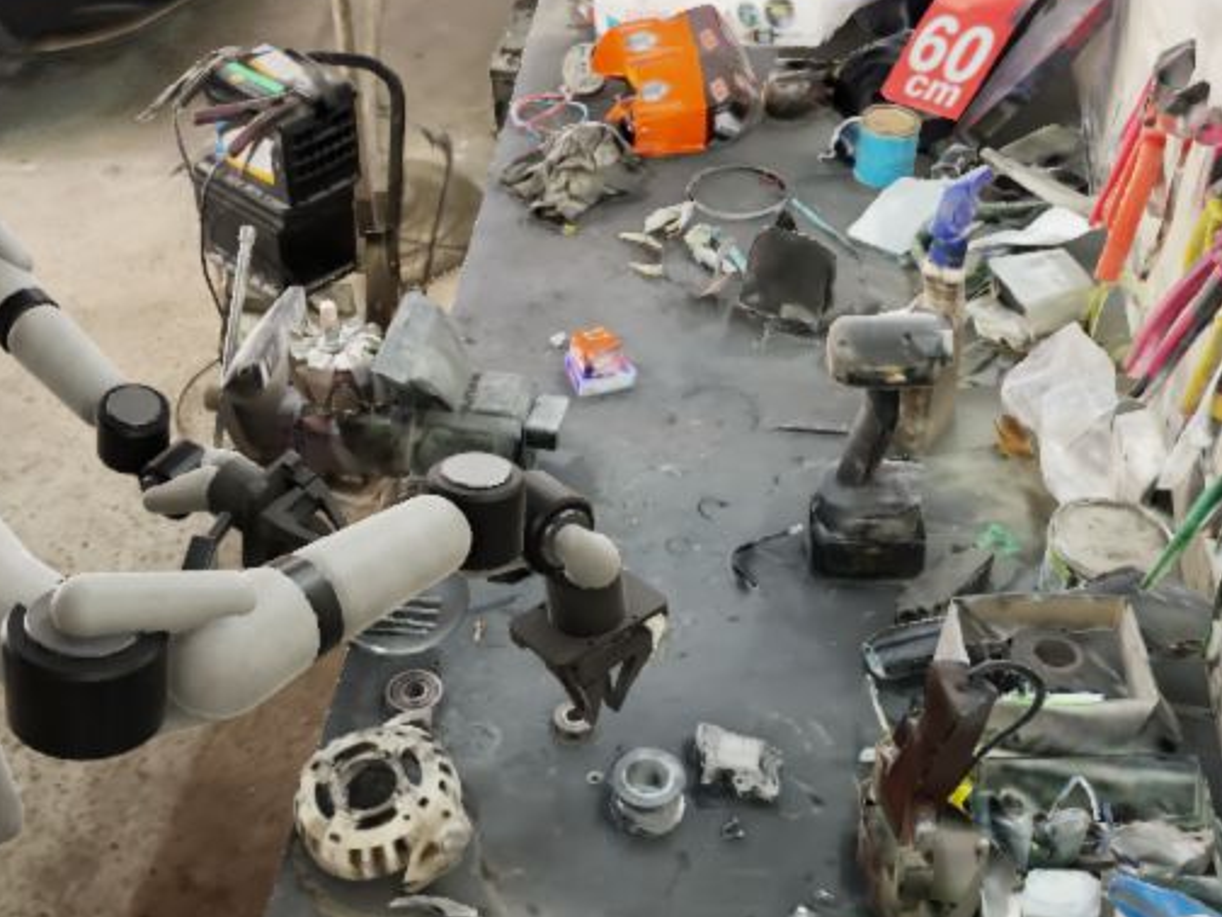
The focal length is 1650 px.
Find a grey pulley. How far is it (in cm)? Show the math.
Pixel: (651, 794)
Edges: (647, 747), (647, 836)
Span in pixels = 836 - 747 = 89 px
Real span ~ 6.7 cm
Distance = focal length * real span / span in pixels = 1650 * 6.7 / 89 = 124.2 cm
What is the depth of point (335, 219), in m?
2.766
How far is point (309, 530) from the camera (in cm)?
142.9
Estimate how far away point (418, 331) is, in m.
1.496
